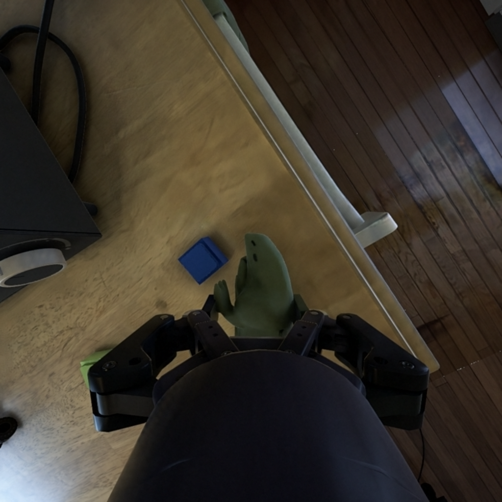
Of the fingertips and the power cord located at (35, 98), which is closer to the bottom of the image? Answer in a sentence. The fingertips are nearer the bottom of the image than the power cord located at (35, 98).
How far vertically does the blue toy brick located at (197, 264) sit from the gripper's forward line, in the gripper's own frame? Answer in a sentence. According to the wrist camera, the blue toy brick located at (197, 264) sits relative to the claw's center line at 0.029 metres up.
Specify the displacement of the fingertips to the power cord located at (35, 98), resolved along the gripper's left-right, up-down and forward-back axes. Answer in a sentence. In the end effector's own frame, reaching the power cord takes a move of 0.213 metres to the left, 0.186 metres up and 0.063 metres forward.
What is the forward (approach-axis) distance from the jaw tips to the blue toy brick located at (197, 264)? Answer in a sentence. The gripper's remaining advance to be level with the blue toy brick located at (197, 264) is 0.021 metres.
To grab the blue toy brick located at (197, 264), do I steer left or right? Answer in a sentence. For alignment with the blue toy brick located at (197, 264), the direction of travel is left.
